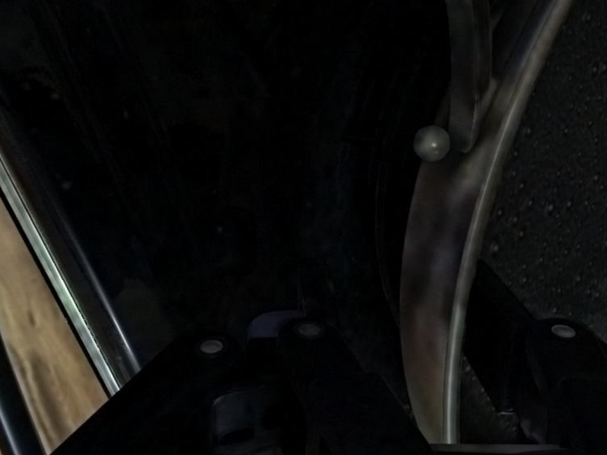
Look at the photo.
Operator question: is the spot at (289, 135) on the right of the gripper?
No
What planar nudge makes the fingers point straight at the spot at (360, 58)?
0.2 inches left, then 2.3 inches up
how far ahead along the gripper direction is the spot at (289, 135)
0.6 inches
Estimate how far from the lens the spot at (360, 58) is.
6.9 inches
